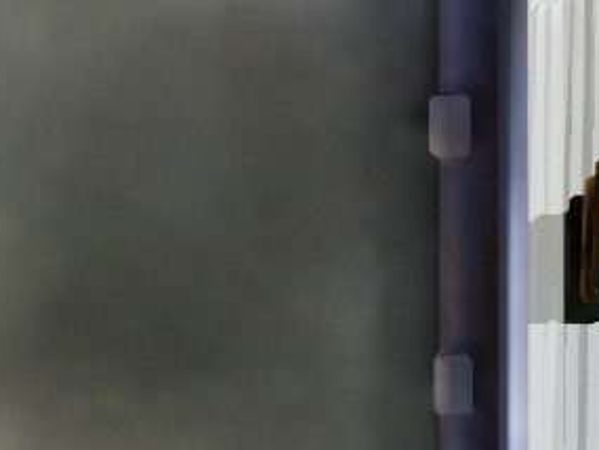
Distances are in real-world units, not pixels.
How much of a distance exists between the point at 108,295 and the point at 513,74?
3.9 centimetres

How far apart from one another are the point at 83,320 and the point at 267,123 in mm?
23

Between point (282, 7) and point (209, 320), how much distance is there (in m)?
0.027

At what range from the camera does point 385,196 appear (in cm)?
13.6

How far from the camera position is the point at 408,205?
5.36 inches

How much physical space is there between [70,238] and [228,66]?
0.020 m

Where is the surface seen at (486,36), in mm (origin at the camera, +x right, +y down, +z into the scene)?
(16, -16, 137)

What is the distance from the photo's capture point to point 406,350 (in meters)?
0.136

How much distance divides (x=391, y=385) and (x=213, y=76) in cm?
3.0

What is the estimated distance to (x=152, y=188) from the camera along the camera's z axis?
134 millimetres

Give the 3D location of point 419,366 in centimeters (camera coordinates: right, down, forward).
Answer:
(1.0, 1.2, 13.7)

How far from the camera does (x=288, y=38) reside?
135 millimetres

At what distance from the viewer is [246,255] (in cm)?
13.5

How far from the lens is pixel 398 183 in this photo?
0.136 m

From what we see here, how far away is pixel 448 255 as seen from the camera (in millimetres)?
137

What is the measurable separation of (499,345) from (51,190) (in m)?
0.040

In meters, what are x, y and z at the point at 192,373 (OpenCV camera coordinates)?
(-0.009, 0.013, 0.135)

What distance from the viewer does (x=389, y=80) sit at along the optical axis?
13.6 centimetres
